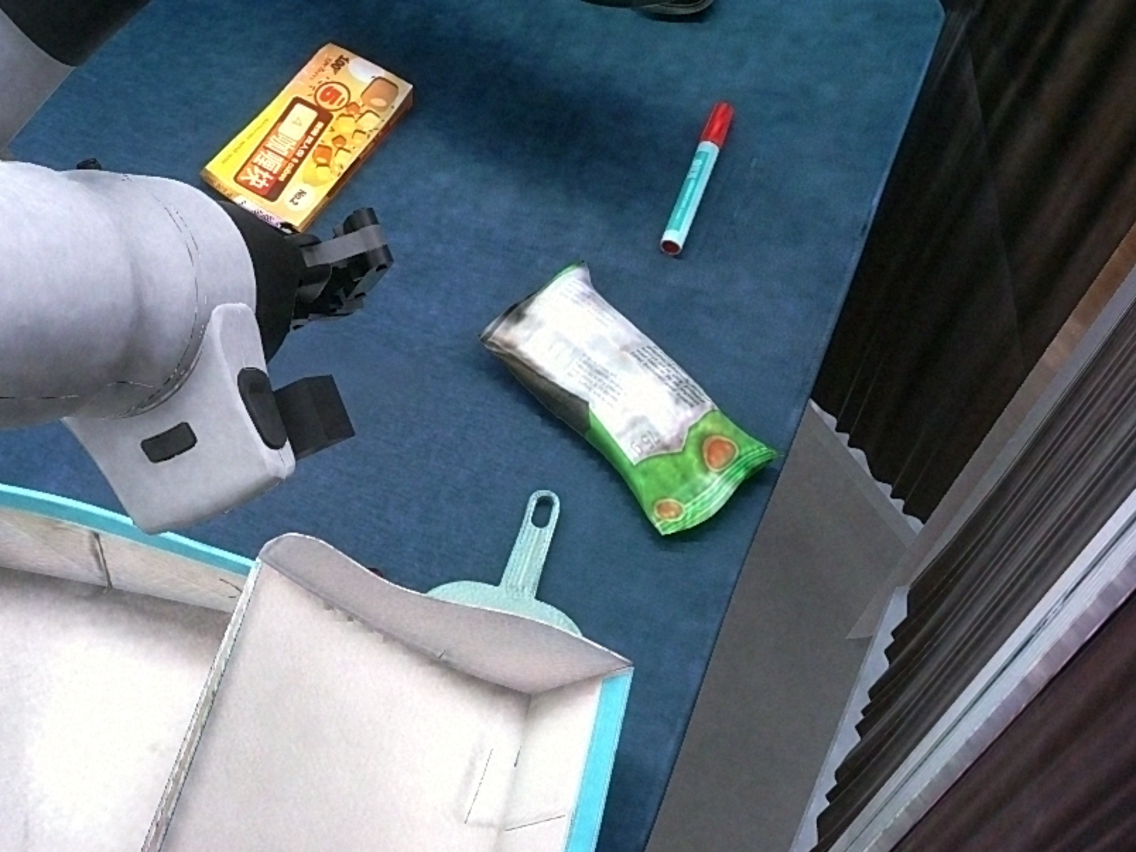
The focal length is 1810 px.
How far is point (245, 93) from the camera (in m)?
1.314
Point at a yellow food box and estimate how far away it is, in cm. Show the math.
Pixel: (329, 110)
Opposite edges: (272, 101), (354, 172)
Span in pixels = sqrt((354 - 272)**2 + (172 - 101)**2) = 108 px
True span ~ 7.8 cm
Distance = focal length * true span / span in pixels = 1810 * 7.8 / 108 = 130.7 cm
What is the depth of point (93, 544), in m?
1.050
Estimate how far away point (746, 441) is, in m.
1.177
